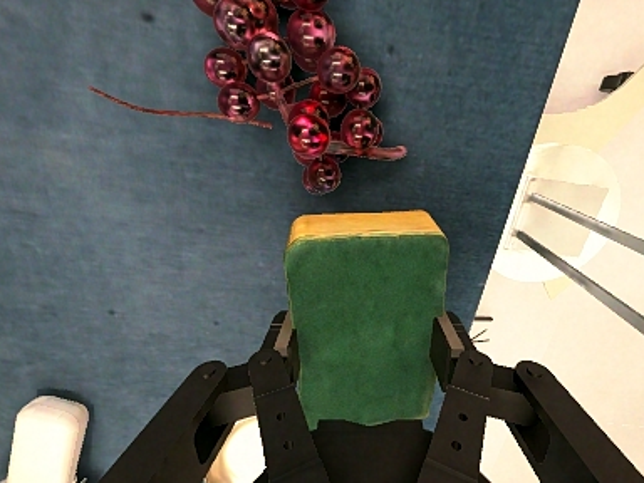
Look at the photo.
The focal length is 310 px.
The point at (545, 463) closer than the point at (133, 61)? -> yes
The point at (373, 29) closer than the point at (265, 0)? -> no
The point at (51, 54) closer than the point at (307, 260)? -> no
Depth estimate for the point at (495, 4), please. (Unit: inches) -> 5.6 inches
